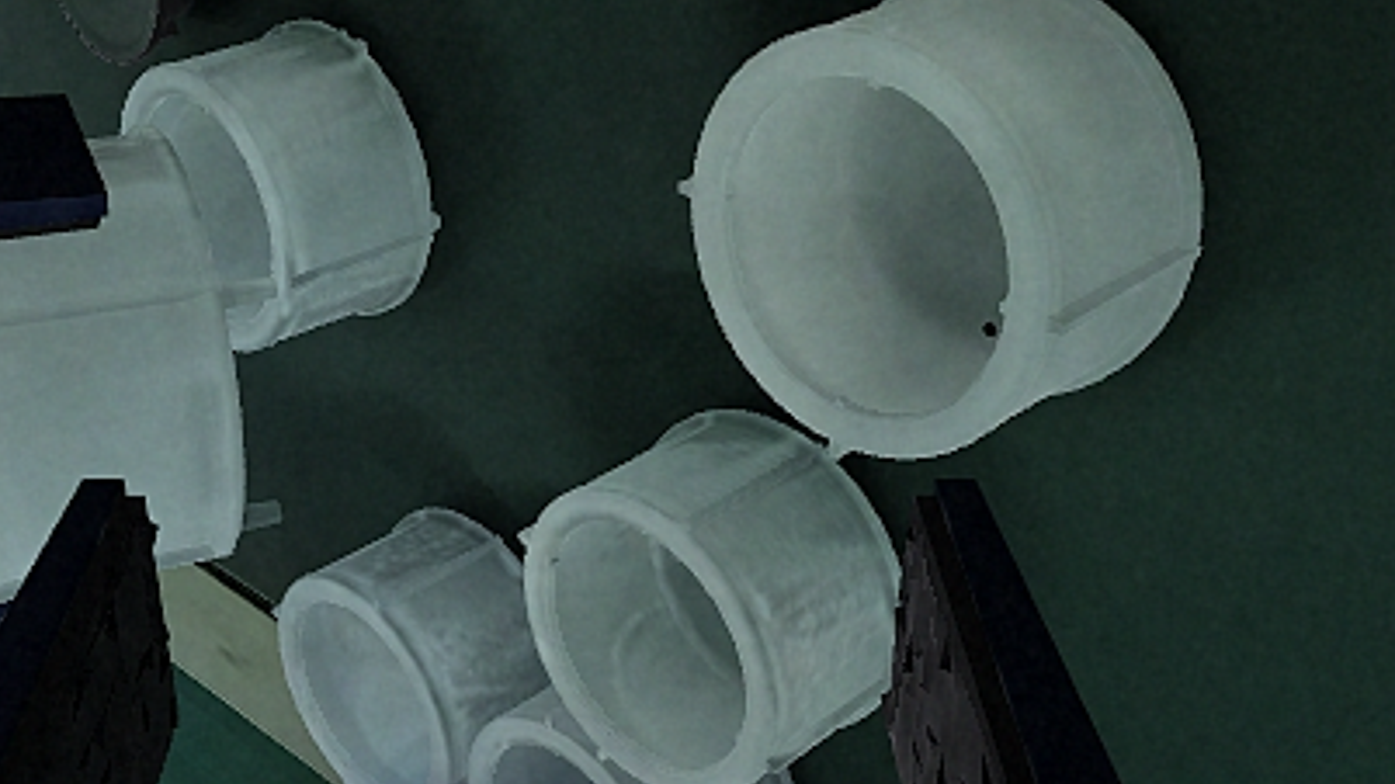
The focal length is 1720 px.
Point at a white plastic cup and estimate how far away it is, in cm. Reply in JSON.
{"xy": [671, 622], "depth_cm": 35.6}
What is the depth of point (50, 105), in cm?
24.2
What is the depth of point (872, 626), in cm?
30.9
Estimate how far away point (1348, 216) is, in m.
0.23
